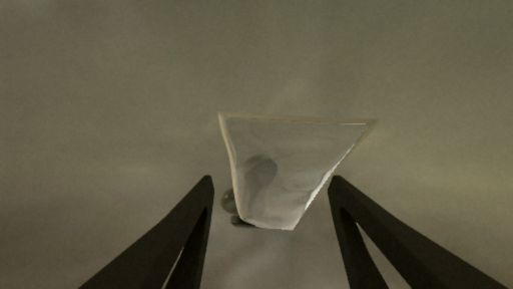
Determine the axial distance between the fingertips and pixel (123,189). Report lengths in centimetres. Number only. 0.6
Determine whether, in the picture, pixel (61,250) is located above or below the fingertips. below
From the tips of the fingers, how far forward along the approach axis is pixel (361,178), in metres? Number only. 0.009
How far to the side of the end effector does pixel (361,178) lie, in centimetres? right 5.5
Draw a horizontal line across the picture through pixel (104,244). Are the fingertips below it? no
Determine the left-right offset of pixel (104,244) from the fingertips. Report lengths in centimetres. left 14.5
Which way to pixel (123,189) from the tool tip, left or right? left
